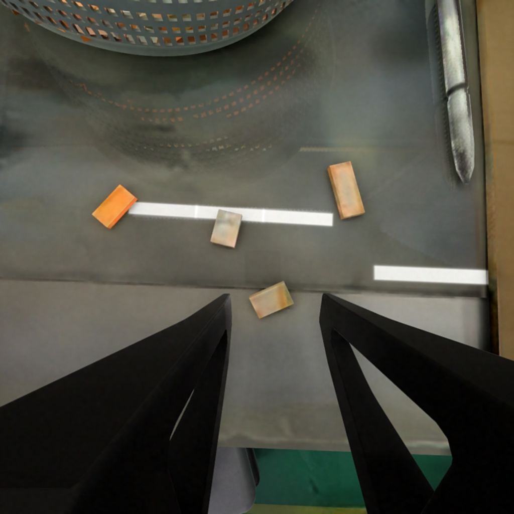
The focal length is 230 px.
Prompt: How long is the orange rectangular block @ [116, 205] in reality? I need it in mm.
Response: about 21 mm

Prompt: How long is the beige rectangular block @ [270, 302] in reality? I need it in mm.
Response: about 19 mm

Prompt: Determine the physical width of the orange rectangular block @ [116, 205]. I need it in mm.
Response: about 12 mm

